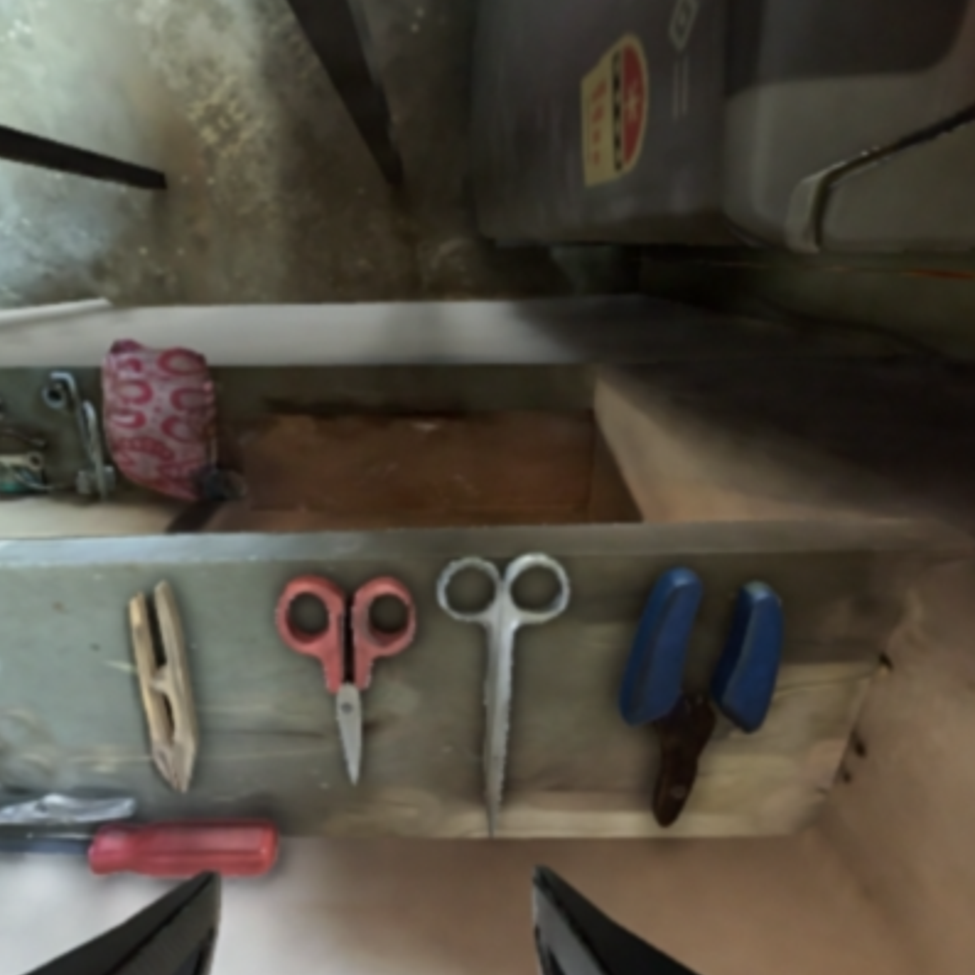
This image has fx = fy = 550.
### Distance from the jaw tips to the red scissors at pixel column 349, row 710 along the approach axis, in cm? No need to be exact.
Approx. 14cm

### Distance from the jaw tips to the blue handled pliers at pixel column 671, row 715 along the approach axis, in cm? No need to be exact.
Approx. 13cm

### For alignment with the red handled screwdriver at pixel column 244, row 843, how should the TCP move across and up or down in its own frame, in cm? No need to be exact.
Left 8cm / down 9cm

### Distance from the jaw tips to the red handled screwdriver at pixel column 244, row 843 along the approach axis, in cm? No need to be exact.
Approx. 16cm

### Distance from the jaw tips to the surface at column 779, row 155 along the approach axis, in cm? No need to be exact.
Approx. 11cm

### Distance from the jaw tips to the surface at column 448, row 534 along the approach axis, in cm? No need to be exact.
Approx. 14cm

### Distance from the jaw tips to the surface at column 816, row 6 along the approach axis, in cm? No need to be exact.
Approx. 9cm

